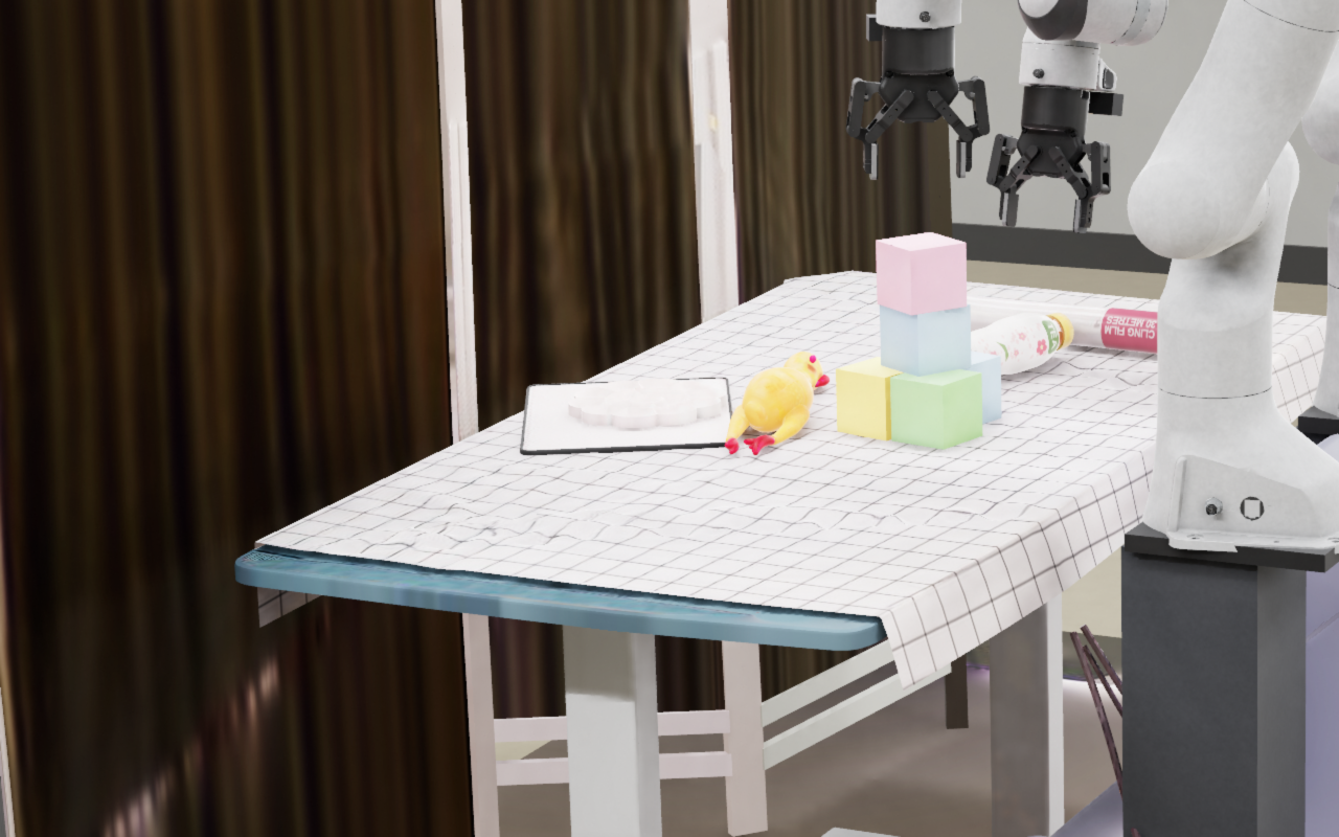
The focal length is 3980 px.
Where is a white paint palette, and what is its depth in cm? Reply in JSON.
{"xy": [687, 397], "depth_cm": 445.4}
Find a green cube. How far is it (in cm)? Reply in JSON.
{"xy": [958, 398], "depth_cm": 426.2}
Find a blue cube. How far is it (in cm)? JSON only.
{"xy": [916, 345], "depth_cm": 427.4}
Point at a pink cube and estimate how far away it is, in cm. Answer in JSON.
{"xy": [901, 271], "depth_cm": 426.5}
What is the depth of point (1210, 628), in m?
3.85
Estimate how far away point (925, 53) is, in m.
4.10
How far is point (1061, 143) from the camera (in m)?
4.51
